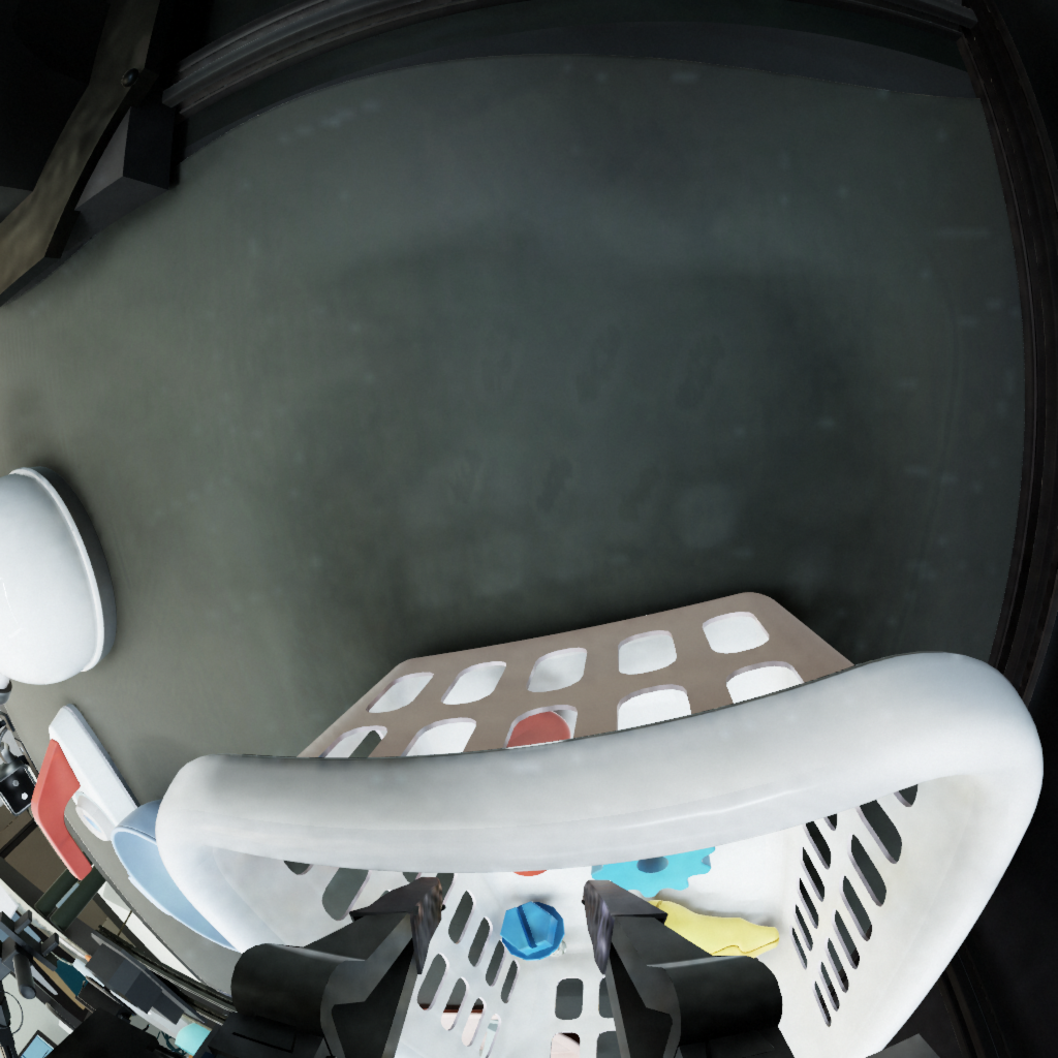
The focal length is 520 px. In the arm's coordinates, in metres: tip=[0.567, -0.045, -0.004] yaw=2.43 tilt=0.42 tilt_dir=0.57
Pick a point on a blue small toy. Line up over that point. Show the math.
Blue small toy: at (540, 938)
Spot straight below the gripper: (528, 813)
Offset right in the image ≈ 0.006 m
Offset up in the image ≈ -0.098 m
Image right, in the arm's axes = (cos(yaw), sin(yaw)) = (cos(2.43), sin(2.43)) = (-0.757, 0.653)
Image up, in the arm's axes = (-sin(yaw), cos(yaw)) = (-0.653, -0.757)
Move = offset right · image right + offset up · image up = 0.006 · (-0.757, 0.653) + (-0.098) · (-0.653, -0.757) = (0.059, 0.078) m
Target = tip + move = (0.567, -0.045) + (0.059, 0.078) = (0.626, 0.033) m
Length of the move = √(0.059² + 0.078²) = 0.098 m
Lined up already (within 0.02 m)? 0.098 ≥ 0.02, so no
